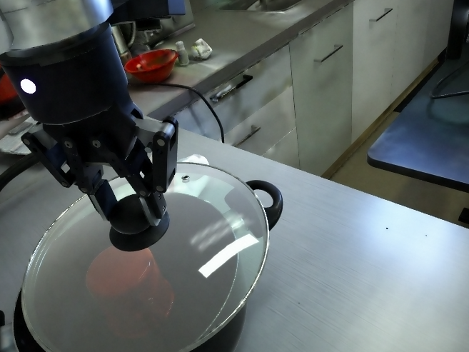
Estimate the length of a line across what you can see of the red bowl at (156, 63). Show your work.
True span ≈ 13.5 cm
Edges: (131, 74), (175, 59)
Apparent span = √((175 - 131)² + (74 - 59)²) = 46 px
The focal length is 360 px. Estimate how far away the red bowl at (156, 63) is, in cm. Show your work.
Depth = focal length · true span / apparent span = 360 · 13.5 / 46 = 105.7 cm
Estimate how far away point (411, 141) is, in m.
0.561
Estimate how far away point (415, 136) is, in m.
0.570
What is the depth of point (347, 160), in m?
2.041
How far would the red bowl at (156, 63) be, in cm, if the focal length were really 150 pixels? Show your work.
Depth = focal length · true span / apparent span = 150 · 13.5 / 46 = 44.0 cm
